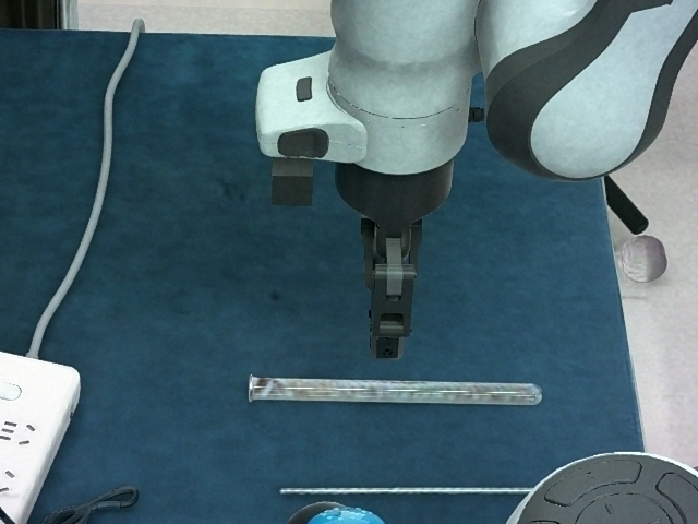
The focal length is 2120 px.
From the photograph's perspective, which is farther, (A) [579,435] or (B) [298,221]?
(B) [298,221]

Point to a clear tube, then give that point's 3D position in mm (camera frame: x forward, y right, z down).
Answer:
[256,385], at (1490, -65, 87)

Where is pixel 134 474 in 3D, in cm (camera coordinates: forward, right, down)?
(144.8, -14.6, 14.5)

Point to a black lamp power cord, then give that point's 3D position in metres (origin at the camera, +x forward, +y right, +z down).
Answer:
(98, 502), at (1.422, -0.168, 0.161)

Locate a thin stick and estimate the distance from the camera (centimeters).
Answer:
[474,490], 145.2 centimeters

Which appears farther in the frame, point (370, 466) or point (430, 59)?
point (370, 466)

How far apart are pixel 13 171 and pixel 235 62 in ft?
0.727

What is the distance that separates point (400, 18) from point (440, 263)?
426 millimetres

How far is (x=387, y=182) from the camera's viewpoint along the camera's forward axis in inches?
51.56

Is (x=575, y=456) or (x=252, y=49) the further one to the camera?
(x=252, y=49)

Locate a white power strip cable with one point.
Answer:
(49,310)

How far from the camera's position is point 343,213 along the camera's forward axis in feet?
5.393

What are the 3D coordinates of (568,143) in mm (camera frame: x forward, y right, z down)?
(1171, 121, -65)

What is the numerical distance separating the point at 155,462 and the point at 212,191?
0.902 feet

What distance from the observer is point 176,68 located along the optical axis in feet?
5.754

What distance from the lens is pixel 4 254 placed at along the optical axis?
1.588m

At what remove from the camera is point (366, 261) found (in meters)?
1.367

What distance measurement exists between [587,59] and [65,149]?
24.93 inches

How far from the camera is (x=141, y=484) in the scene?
1442mm

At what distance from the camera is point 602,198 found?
167.5 cm

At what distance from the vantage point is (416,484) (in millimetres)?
1458
